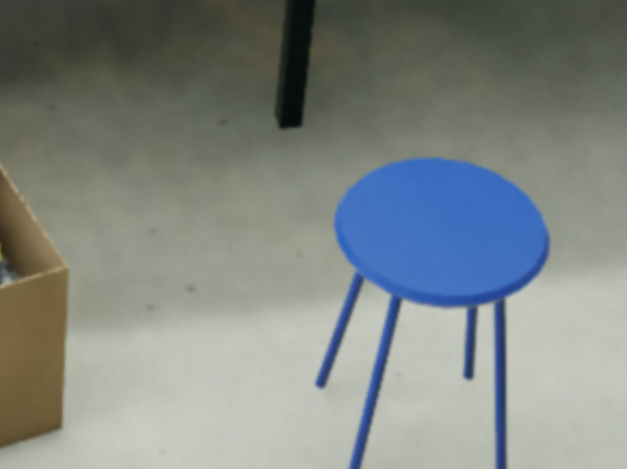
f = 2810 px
[INFO] true distance pixel (269,461) to pixel (442,221): 0.50 m
[INFO] true distance pixel (282,124) to pixel (405,379): 0.63 m
[INFO] true distance pixel (364,238) to pixel (390,83): 1.02 m
[INFO] nearest pick (pixel (357,9), pixel (269,461)): pixel (269,461)
[INFO] nearest to cam (pixel (364,238)|pixel (282,124)): pixel (364,238)
